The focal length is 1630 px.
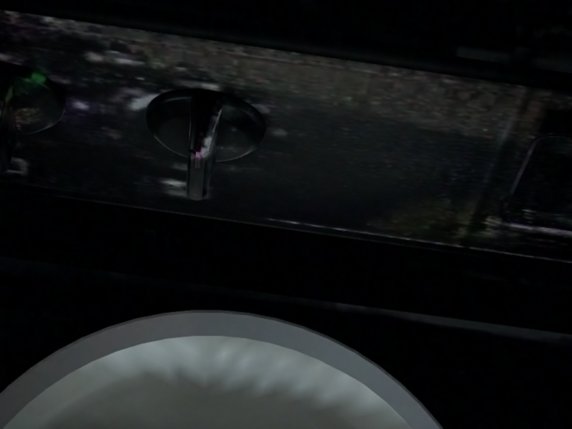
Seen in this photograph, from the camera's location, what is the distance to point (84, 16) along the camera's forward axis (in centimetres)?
54.1

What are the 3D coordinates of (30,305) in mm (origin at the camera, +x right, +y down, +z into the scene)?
(-125, 45, 798)

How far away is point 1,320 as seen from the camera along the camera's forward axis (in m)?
0.798

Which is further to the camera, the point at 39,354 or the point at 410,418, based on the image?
the point at 39,354

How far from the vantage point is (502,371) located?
2.640 feet

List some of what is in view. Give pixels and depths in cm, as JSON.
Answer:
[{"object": "burner knob", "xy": [240, 130], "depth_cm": 58.0}]

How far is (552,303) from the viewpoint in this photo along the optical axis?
79.9 centimetres

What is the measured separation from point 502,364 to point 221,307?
14.1 cm

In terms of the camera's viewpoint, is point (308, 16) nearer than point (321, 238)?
Yes

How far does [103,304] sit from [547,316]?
0.218 metres

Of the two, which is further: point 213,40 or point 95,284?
point 95,284

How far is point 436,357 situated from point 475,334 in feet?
0.075

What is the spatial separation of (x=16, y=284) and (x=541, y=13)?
0.350 metres

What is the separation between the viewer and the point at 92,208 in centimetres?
79.9

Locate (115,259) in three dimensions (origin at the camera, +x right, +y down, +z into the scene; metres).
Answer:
(-0.083, 0.022, 0.795)

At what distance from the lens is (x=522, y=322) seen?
0.802 meters

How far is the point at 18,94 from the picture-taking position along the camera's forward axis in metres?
0.575

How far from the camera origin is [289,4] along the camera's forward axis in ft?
1.759
